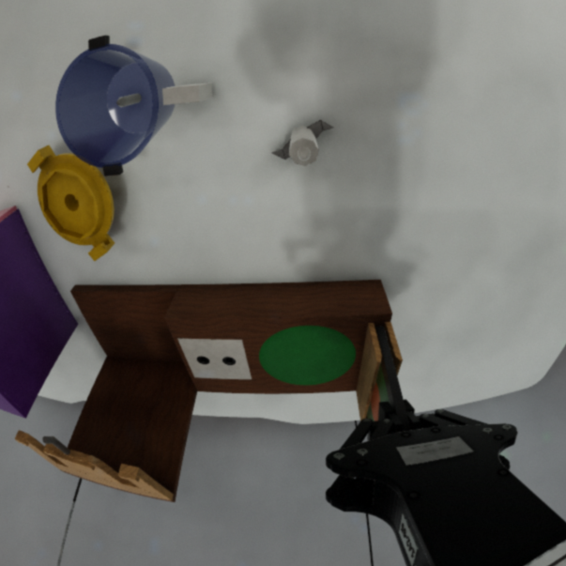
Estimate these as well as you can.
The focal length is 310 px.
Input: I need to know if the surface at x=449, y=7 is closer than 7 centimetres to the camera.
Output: No
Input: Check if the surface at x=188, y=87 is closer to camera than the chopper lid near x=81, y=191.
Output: Yes
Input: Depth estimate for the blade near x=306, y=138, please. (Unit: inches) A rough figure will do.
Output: 6 inches
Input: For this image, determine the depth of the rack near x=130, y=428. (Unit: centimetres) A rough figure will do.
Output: 24 centimetres
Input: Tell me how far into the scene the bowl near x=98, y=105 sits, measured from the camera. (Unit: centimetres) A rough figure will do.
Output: 15 centimetres
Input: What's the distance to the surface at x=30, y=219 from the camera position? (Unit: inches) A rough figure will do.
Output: 9 inches
